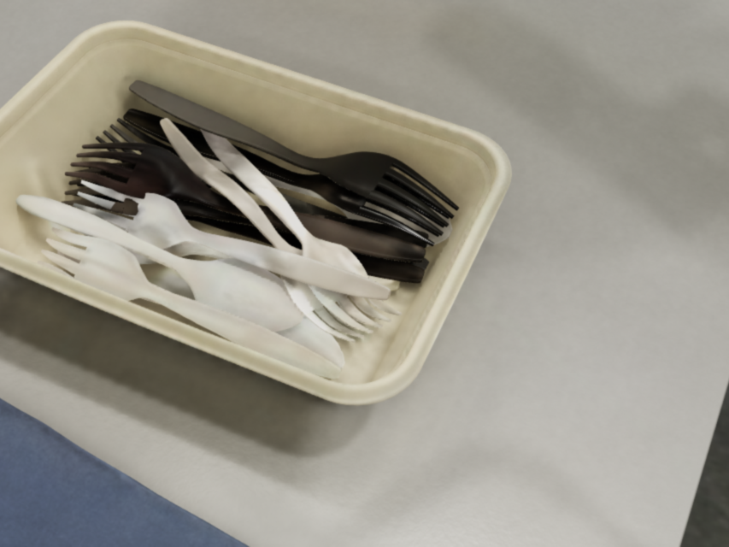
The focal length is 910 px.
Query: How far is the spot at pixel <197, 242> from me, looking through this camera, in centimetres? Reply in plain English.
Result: Somewhere near 40.0 cm.
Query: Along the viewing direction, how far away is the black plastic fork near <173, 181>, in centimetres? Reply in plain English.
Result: The depth is 41.5 cm.
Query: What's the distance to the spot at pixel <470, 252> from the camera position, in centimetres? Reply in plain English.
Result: Somewhere near 36.2 cm.
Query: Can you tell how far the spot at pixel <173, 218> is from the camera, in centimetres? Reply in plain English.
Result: 40.5 cm, roughly.
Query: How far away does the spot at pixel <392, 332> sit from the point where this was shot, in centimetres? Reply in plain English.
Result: The spot at pixel <392, 332> sits about 39.5 cm away.
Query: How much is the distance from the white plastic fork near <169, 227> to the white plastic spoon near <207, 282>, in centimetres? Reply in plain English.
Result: 3.3 cm or so.
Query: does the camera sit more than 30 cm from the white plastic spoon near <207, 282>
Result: yes
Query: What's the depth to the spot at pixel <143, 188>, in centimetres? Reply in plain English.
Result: It's roughly 41.4 cm from the lens.
